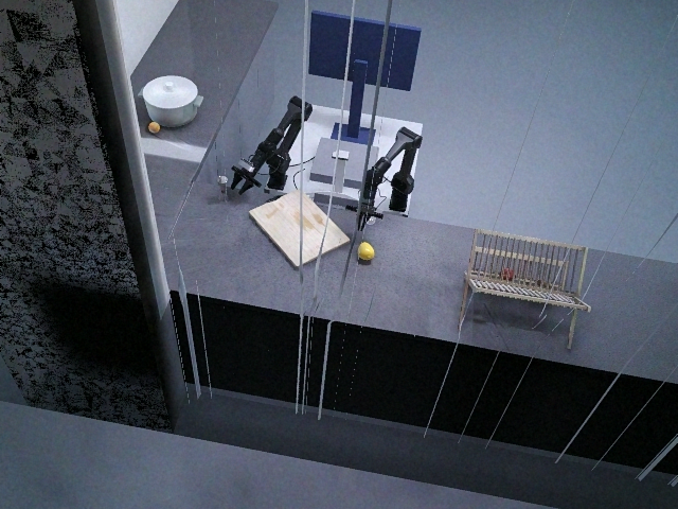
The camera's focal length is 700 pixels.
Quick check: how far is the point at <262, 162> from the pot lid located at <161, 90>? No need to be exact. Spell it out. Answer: seventy centimetres
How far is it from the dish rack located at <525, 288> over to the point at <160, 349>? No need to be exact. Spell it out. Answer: one hundred forty-six centimetres
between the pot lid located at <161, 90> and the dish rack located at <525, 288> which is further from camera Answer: the pot lid
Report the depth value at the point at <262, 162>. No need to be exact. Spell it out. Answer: three hundred six centimetres
